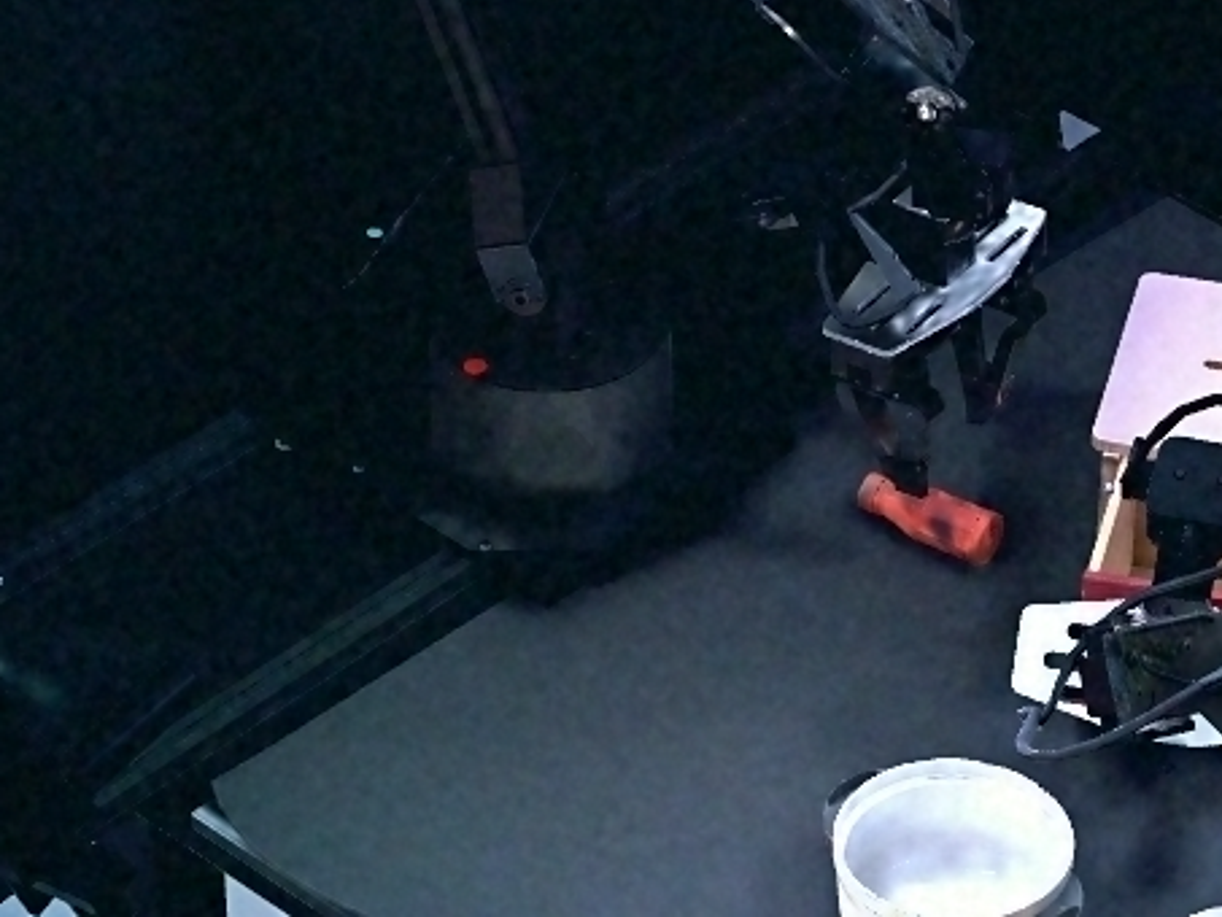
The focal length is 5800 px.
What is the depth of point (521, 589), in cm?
295.7
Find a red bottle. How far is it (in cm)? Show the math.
Pixel: (964, 538)
Edge pixels: (860, 484), (998, 544)
Span in pixels = sqrt((998 - 860)**2 + (544 - 484)**2) = 150 px
Actual span ~ 7.9 cm
Depth = focal length * actual span / span in pixels = 5800 * 7.9 / 150 = 305.5 cm
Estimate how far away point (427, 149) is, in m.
3.146
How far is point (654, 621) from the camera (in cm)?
295.4
